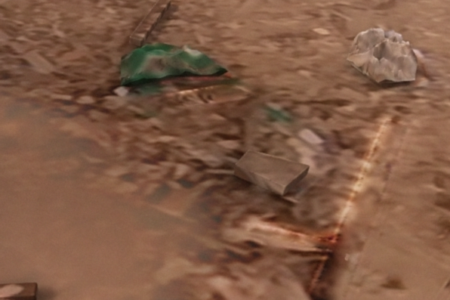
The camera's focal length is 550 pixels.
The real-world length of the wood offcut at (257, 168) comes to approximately four centimetres.
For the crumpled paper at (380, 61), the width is five centimetres.
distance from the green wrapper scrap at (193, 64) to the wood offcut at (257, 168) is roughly eleven centimetres
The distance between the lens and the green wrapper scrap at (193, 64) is thirty-nine centimetres.
